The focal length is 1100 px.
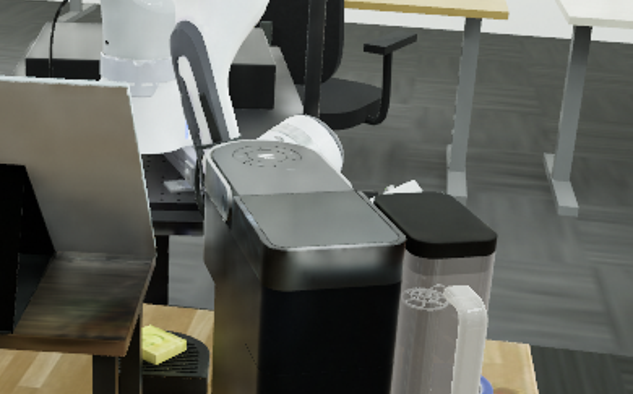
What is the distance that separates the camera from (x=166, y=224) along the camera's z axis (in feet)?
5.08

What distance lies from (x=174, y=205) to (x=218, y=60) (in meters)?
0.43

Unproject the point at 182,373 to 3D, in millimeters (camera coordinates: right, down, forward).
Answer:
(-150, 199, 1222)

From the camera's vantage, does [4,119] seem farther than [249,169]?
No

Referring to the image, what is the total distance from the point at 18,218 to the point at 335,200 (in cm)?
27.7

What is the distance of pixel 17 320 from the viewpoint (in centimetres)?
95.1

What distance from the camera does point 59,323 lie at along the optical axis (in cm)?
95.6

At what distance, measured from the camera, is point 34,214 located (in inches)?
39.96

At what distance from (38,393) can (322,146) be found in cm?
43.0

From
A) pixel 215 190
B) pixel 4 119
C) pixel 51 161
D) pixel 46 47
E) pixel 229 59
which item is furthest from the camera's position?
pixel 46 47

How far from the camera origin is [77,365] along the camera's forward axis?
1282 mm

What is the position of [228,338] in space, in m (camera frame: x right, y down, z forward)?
(-0.082, 0.130, 1.008)

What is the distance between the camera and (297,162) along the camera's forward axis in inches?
41.93

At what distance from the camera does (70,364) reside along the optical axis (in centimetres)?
128.5

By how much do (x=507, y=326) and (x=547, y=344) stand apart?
0.14 m

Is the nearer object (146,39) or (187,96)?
(187,96)

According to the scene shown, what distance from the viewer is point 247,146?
3.621 ft
